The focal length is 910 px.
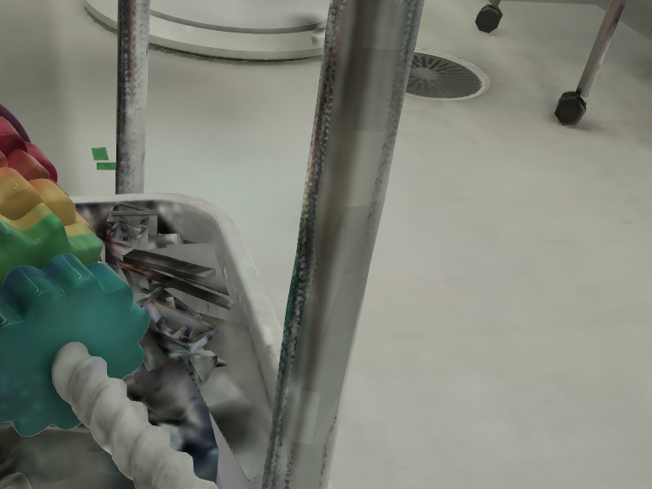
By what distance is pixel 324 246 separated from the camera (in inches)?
11.30

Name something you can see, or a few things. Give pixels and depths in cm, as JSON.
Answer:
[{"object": "rainbow toy", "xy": [169, 471], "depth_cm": 40.8}]

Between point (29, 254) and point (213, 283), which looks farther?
point (213, 283)

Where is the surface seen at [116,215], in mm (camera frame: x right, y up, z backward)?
(-158, 22, -686)

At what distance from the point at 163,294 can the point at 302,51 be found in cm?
116.4

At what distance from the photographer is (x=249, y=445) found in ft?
1.799

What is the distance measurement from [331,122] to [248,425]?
332 mm

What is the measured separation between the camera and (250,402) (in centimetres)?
57.2

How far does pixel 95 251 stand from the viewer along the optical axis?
527 millimetres

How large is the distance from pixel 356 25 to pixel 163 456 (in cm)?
24.8

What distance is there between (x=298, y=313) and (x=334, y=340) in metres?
0.015

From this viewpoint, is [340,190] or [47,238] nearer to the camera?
[340,190]

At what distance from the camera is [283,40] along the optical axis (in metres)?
1.719

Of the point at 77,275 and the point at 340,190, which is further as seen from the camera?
the point at 77,275

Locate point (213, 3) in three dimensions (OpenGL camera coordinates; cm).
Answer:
(-22.2, 47.5, -179.5)

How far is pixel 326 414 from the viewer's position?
327mm

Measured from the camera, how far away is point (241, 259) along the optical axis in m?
0.665

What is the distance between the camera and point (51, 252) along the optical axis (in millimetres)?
508
